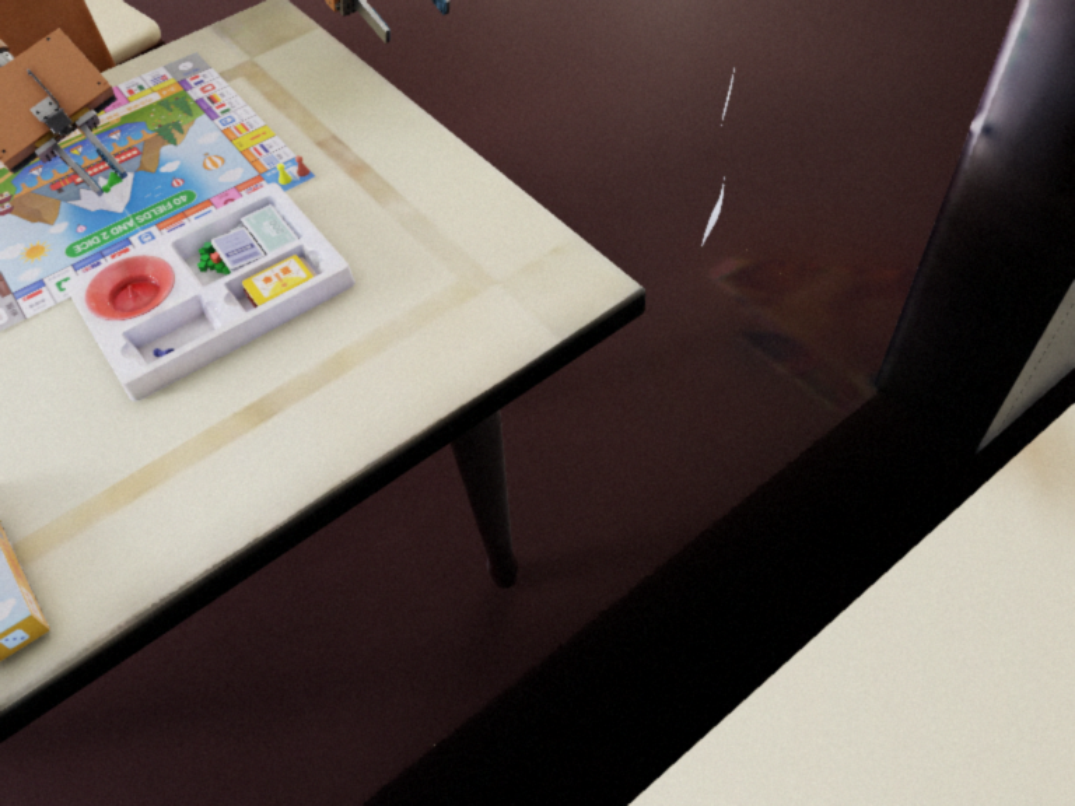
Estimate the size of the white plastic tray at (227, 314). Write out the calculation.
Physical size ≈ 27.3 cm
Edges: (98, 343), (316, 227)
Apparent size = √((316 − 98)² + (343 − 227)²) = 247 px
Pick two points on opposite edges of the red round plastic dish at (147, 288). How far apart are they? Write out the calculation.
Physical size ≈ 10.3 cm
Edges: (86, 309), (172, 266)
Apparent size = √((172 − 86)² + (309 − 266)²) = 96 px
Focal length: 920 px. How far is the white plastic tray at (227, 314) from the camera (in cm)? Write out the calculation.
Distance from the camera = focal length × physical size ÷ apparent size = 920 × 27.3 ÷ 247 = 101.7 cm
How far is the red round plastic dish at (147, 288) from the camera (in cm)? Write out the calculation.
Distance from the camera = focal length × physical size ÷ apparent size = 920 × 10.3 ÷ 96 = 98.7 cm
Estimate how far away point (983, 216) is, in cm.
143.1
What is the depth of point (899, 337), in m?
1.729
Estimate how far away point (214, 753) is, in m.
1.508
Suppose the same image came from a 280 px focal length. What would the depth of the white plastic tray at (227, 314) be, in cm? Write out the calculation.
Distance from the camera = focal length × physical size ÷ apparent size = 280 × 27.3 ÷ 247 = 30.9 cm
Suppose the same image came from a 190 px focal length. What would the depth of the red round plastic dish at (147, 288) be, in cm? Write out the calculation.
Distance from the camera = focal length × physical size ÷ apparent size = 190 × 10.3 ÷ 96 = 20.4 cm
